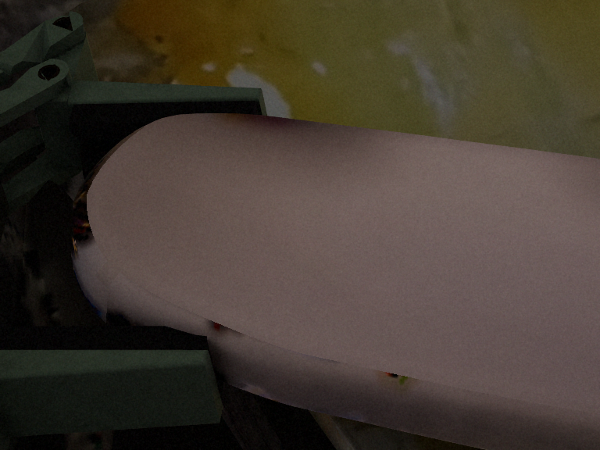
pixel (304, 337) z distance from camera - 534 mm
pixel (323, 330) depth from viewpoint - 536 mm
camera depth of pixel (2, 436) - 547 mm
pixel (598, 370) depth value - 540 mm
lens-to-pixel (362, 269) distance - 551 mm
depth reading for pixel (101, 287) - 548 mm
lens-to-pixel (572, 142) distance - 681 mm
true distance pixel (304, 337) to pixel (598, 370) - 70 mm
